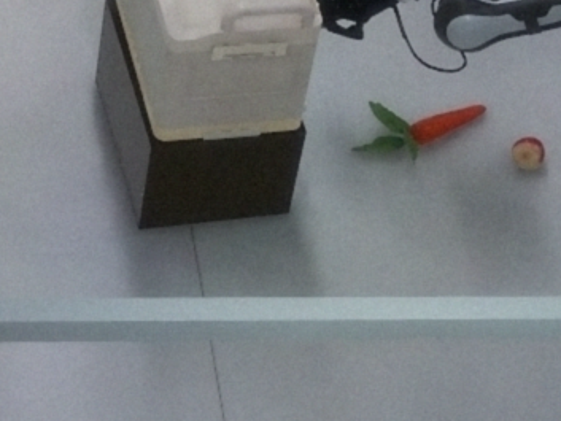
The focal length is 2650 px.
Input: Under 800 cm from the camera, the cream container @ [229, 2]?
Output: Yes
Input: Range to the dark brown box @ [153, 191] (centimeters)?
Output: Roughly 438 cm
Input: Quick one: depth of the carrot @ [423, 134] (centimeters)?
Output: Roughly 464 cm
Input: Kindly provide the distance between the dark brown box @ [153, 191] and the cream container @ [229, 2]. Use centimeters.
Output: Roughly 36 cm
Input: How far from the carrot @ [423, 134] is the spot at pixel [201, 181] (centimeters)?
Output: Roughly 46 cm
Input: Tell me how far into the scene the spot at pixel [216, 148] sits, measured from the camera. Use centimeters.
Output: Roughly 434 cm
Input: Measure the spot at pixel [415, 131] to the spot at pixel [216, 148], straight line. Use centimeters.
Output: Roughly 45 cm
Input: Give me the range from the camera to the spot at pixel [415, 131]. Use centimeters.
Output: Roughly 464 cm
